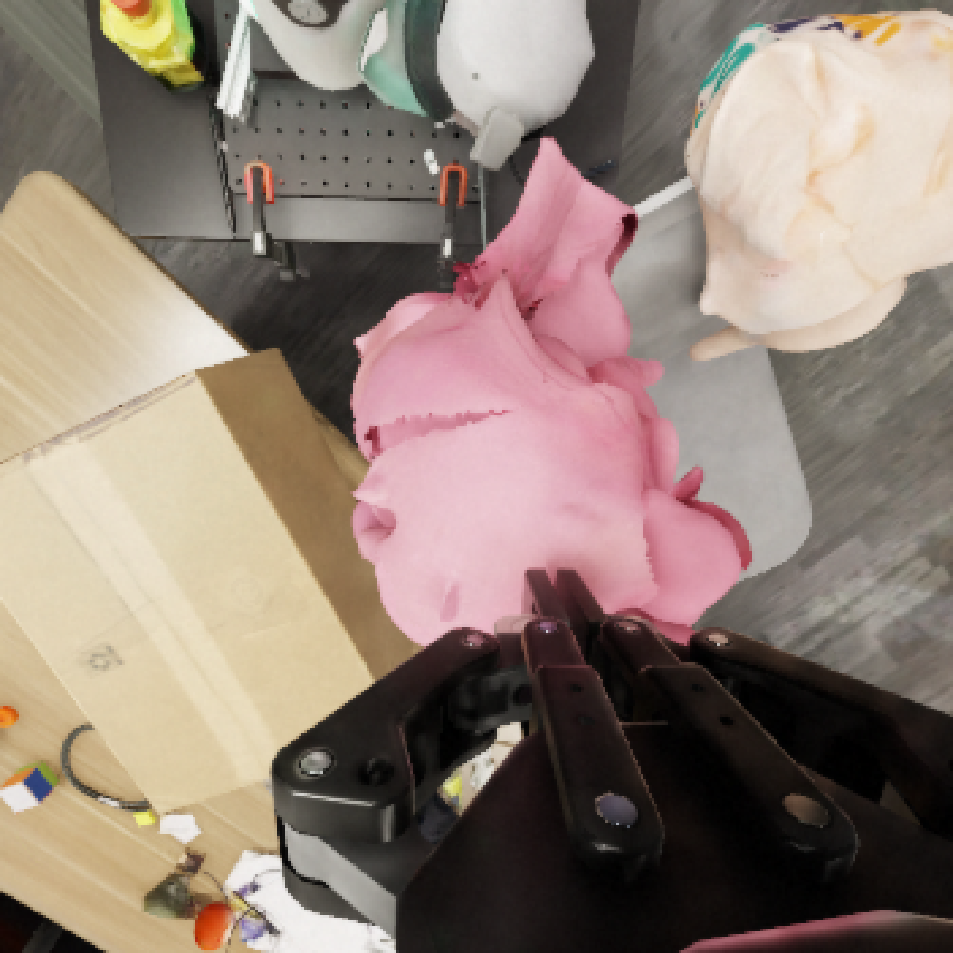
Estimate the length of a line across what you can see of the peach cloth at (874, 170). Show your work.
Actual span ≈ 21.8 cm
Endpoints: (867, 13), (882, 317)
Span in pixels = sqrt((882 - 867)^2 + (317 - 13)^2) = 304 px
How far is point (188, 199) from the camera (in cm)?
64.0
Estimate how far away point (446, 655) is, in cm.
11.4
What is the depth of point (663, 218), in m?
0.396
